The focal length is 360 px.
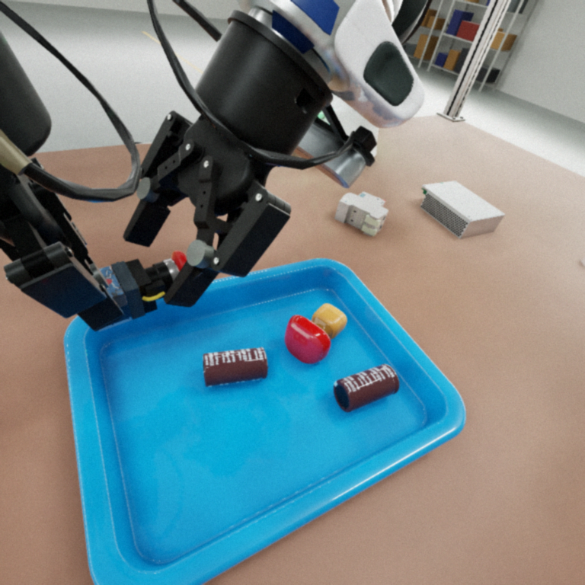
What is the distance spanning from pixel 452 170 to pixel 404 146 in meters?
0.147

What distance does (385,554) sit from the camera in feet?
0.929

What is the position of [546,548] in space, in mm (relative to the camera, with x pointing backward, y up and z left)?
(-306, -218, -216)

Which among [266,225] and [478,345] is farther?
[478,345]

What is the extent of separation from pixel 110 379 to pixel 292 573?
230 mm

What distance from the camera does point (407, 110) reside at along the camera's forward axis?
21.8cm

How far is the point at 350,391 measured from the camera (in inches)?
13.51

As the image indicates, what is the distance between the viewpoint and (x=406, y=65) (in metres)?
0.209

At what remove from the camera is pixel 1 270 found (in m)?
0.428

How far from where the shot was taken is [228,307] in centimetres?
43.4

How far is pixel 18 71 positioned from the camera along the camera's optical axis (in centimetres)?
15.4

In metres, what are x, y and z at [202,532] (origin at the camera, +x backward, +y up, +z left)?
(-0.272, -0.182, 0.068)

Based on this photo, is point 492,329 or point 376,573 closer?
point 376,573

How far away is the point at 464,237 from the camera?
0.655 metres

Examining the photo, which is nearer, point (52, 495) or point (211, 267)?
point (211, 267)

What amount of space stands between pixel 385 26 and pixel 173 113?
162 mm

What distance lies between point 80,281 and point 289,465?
23.4cm
